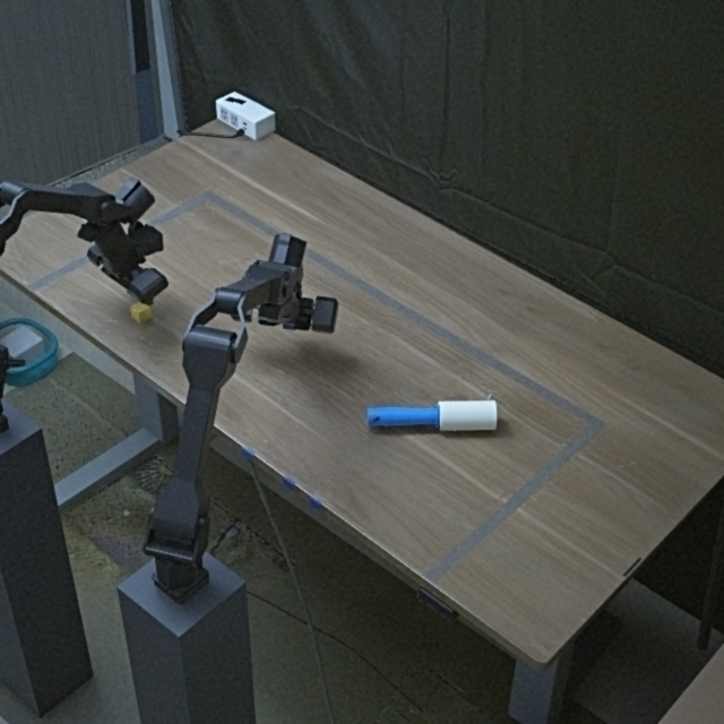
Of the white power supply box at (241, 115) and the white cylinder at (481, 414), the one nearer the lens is the white cylinder.
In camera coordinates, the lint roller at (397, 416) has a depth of 2.2 metres.
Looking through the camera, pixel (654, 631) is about 2.9 metres away.
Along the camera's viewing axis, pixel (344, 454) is 2.2 metres out.
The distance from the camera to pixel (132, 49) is 4.1 metres.
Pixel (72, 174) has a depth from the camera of 4.1 metres.
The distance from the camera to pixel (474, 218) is 2.7 metres.
